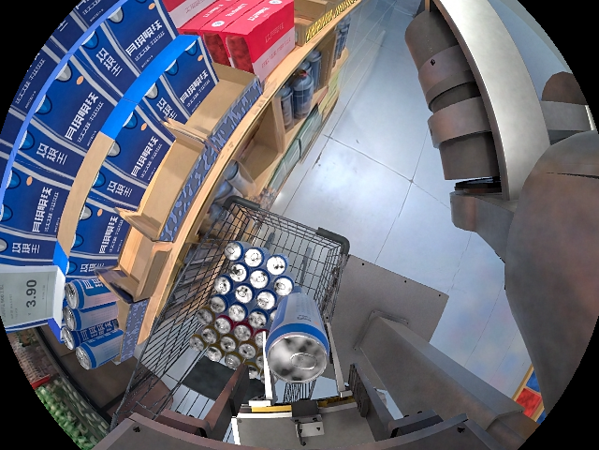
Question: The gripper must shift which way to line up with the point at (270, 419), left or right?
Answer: I'm going with left.

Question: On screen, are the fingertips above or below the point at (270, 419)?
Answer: In the picture, the fingertips are above the point at (270, 419).

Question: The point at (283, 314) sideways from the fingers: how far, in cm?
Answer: It's 1.8 cm to the left.

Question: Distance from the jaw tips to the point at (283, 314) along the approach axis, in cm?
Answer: The point at (283, 314): 7.7 cm.

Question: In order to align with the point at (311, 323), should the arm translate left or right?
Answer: My answer: right.

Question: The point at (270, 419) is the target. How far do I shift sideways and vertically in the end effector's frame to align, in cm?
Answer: The gripper should go 3.0 cm to the left and 7.4 cm down.

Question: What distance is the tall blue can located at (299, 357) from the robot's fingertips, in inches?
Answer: It's 0.9 in.

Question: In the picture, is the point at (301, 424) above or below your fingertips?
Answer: In the picture, the point at (301, 424) is below the fingertips.

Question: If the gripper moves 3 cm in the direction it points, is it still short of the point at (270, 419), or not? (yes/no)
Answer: No

